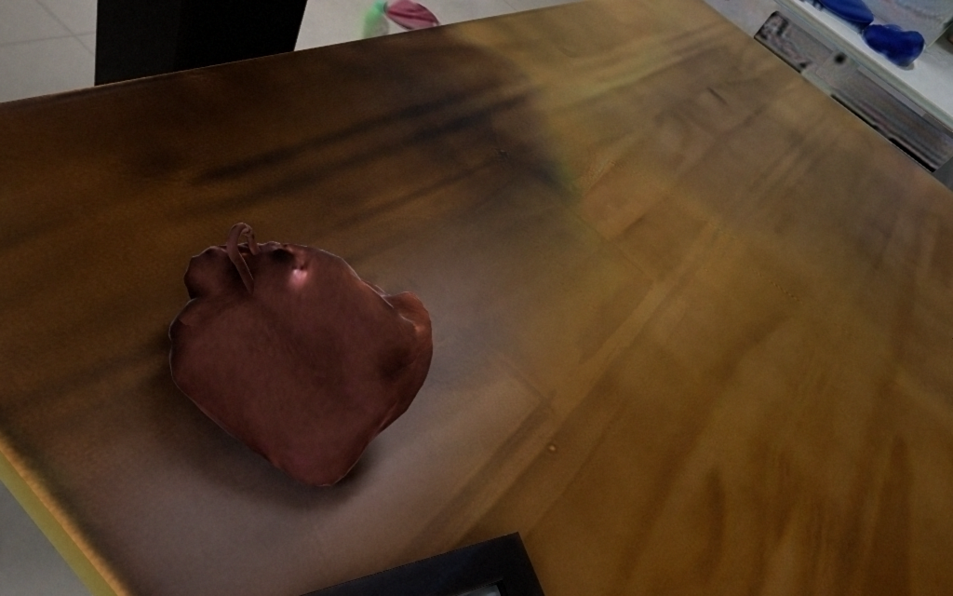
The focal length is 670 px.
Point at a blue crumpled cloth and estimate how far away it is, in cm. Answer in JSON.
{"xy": [893, 40], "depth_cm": 116.9}
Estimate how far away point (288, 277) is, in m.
0.252
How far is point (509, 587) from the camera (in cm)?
25.6
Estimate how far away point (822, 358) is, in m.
0.489
